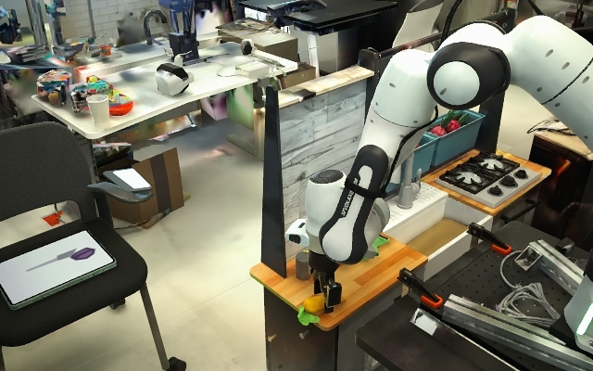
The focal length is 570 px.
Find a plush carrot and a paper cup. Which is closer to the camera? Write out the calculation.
Plush carrot: at (304, 317), depth ≈ 133.2 cm
Paper cup: at (102, 114), depth ≈ 215.9 cm
Comparison: 133.2 < 215.9
Answer: plush carrot
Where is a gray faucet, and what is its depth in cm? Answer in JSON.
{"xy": [407, 181], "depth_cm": 171.2}
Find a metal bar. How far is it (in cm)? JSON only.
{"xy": [459, 339], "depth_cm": 106.8}
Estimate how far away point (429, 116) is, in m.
0.991
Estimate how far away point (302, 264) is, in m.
1.428
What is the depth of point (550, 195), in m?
2.414
